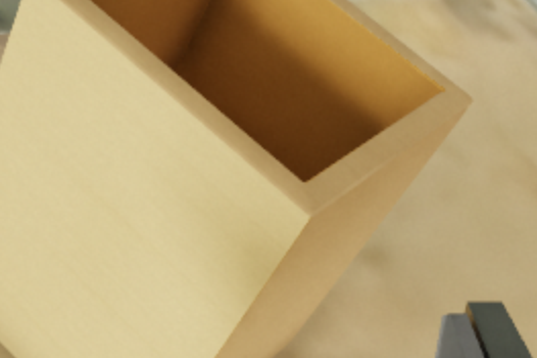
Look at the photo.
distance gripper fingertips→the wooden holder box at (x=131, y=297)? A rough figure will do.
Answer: Roughly 0.11 meters.
